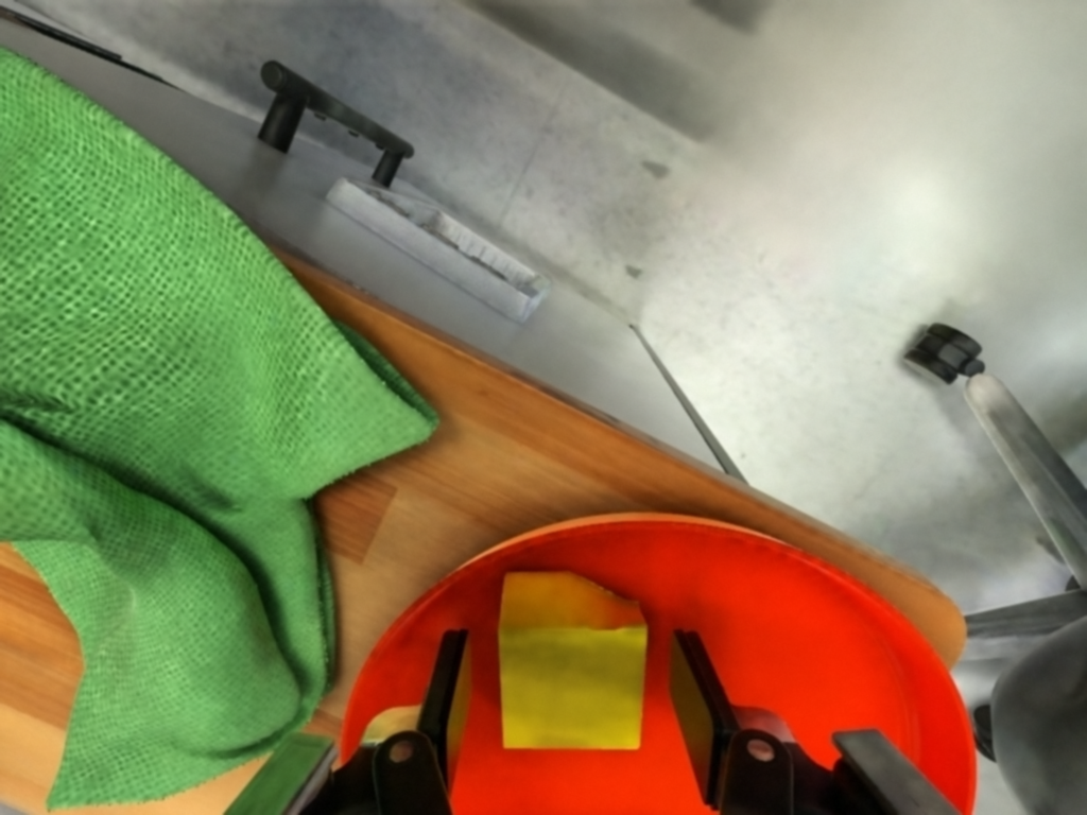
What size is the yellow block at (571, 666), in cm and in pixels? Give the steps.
Real size ≈ 4.9 cm
Endpoints: (571, 748), (573, 574)
Apparent size = √((573 - 571)² + (748 - 574)²) = 174 px
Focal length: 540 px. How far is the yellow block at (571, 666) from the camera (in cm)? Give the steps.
Distance = focal length × real size / apparent size = 540 × 4.9 / 174 = 15.2 cm
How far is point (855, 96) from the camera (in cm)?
62.1
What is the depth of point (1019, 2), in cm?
58.6
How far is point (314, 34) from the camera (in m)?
0.645
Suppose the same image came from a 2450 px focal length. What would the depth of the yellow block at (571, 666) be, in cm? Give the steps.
Distance = focal length × real size / apparent size = 2450 × 4.9 / 174 = 69.0 cm
